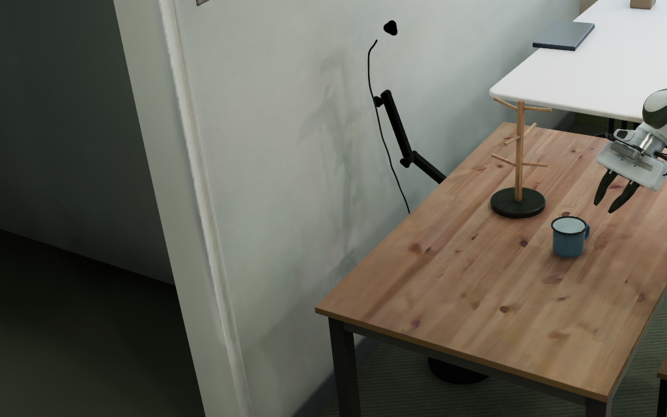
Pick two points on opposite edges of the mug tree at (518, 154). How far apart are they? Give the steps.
True size: about 33.7 cm
Edges: (515, 218), (522, 99)
Size in pixels = sqrt((522 - 515)^2 + (218 - 99)^2) = 119 px
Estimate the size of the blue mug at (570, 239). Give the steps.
True size: about 11.3 cm
Edges: (570, 216), (570, 257)
Size in pixels = 257 - 216 = 41 px
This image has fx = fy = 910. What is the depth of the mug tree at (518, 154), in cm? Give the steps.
Depth = focal length * true size / size in pixels = 910 * 33.7 / 119 = 257.7 cm
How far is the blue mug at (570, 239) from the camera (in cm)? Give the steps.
Depth = focal length * true size / size in pixels = 910 * 11.3 / 41 = 250.8 cm
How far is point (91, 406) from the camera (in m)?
3.16
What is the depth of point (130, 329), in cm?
352.8
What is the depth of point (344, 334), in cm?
234.2
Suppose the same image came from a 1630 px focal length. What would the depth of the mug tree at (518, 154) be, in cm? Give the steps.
Depth = focal length * true size / size in pixels = 1630 * 33.7 / 119 = 461.6 cm
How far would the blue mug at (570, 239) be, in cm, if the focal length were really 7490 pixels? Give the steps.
Depth = focal length * true size / size in pixels = 7490 * 11.3 / 41 = 2064.3 cm
